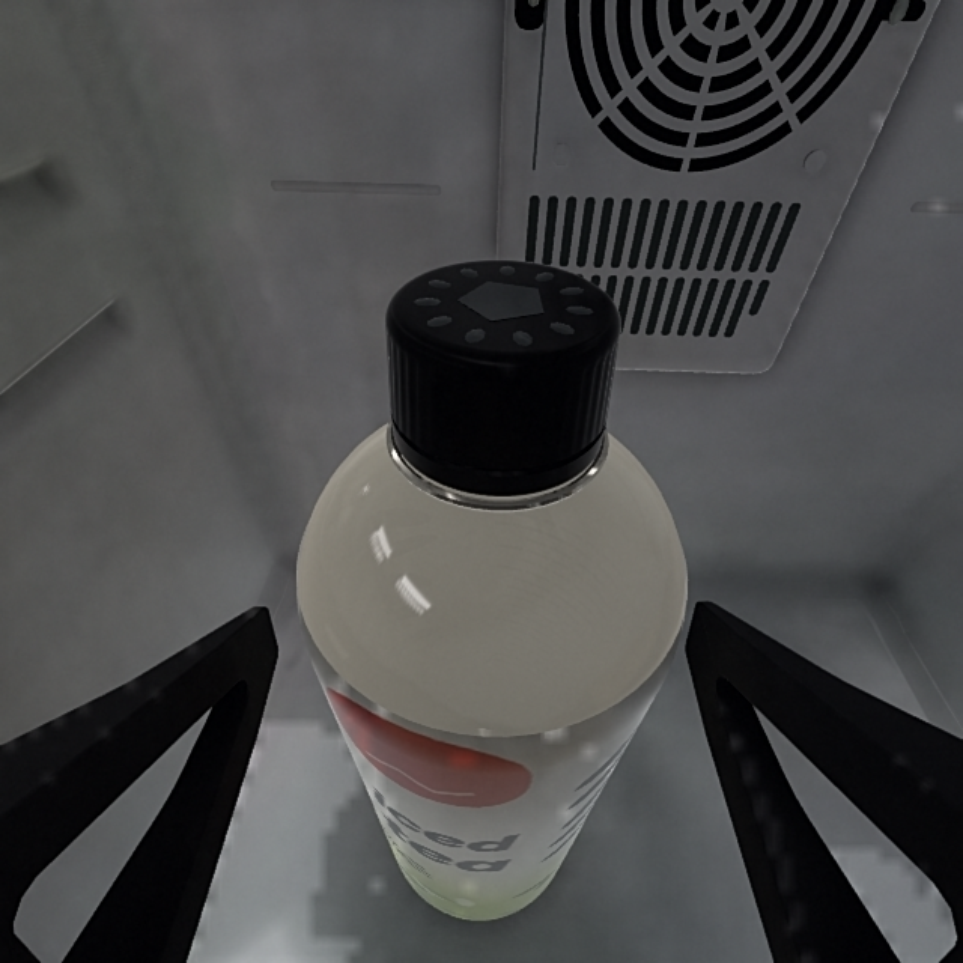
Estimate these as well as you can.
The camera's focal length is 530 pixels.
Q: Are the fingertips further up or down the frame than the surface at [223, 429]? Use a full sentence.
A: The fingertips are further down in the frame.
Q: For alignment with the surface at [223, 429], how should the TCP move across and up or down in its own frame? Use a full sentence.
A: The sideways and vertical offset from the gripper's axis to the surface at [223, 429] is 11.6 cm to the left and 1.1 cm down.
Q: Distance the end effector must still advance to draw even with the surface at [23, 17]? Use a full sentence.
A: Along the gripper's pointing direction, the surface at [23, 17] lies ahead of the fingertips by 8.5 cm.
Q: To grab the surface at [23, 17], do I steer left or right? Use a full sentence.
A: The side of the gripper that the surface at [23, 17] is on is the left.
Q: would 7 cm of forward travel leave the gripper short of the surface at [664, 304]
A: yes
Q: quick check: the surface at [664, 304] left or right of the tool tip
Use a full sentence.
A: In the photo, the surface at [664, 304] is found to the right of the gripper.
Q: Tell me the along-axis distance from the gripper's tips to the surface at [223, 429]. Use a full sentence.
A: The forward offset of the surface at [223, 429] from the gripper's fingertips along the tool axis is 13.2 cm.
